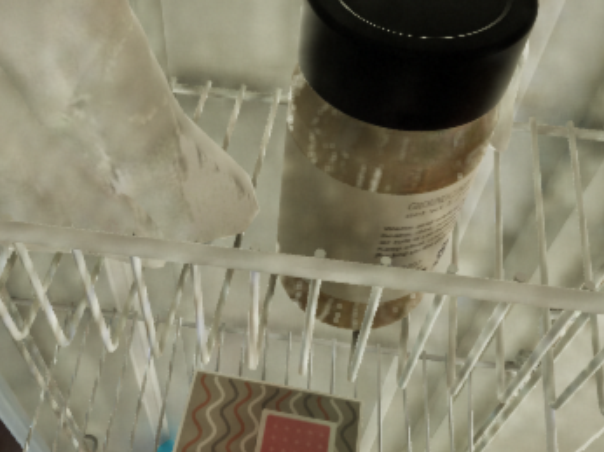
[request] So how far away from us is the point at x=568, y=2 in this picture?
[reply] roughly 0.233 m
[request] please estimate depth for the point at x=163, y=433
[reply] roughly 0.609 m
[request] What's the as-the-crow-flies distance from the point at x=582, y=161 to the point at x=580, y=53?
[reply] roughly 0.053 m
